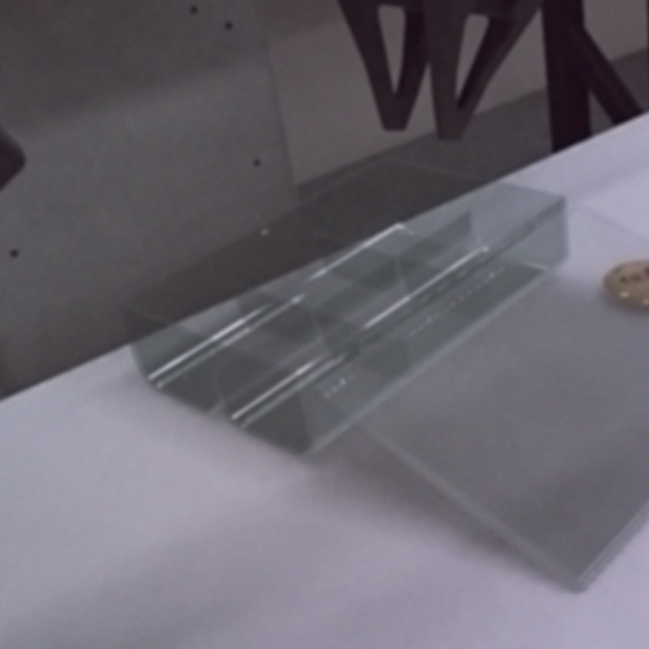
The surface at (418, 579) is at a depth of thirty-eight centimetres.
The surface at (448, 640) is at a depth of thirty-six centimetres.
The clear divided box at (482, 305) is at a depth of forty-six centimetres.
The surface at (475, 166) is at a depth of two hundred twenty-eight centimetres.
